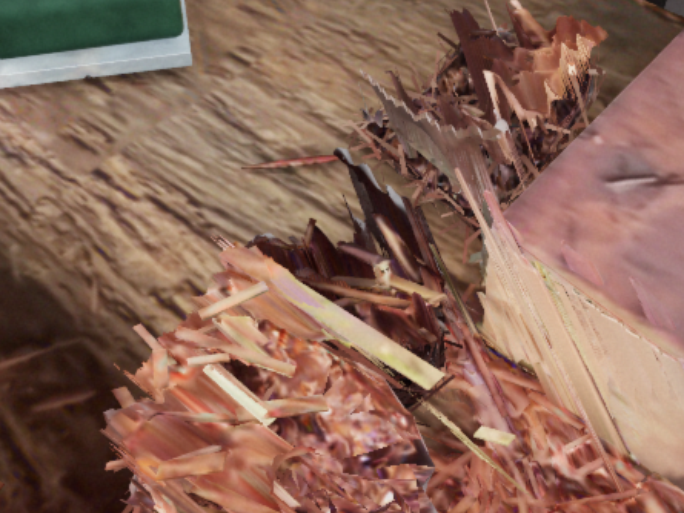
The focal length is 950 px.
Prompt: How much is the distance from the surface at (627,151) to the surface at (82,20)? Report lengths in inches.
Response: 8.7 inches

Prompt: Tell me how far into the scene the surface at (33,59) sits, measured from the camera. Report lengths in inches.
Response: 15.0 inches

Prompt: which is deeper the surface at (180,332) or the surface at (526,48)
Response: The surface at (526,48)

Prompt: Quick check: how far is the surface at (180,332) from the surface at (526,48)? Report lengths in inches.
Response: 7.1 inches

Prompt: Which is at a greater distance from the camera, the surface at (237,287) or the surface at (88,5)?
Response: The surface at (88,5)

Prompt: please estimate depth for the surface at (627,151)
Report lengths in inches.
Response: 10.3 inches

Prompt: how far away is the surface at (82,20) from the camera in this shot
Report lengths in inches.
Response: 14.6 inches

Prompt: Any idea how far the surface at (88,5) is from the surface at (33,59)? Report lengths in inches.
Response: 1.4 inches

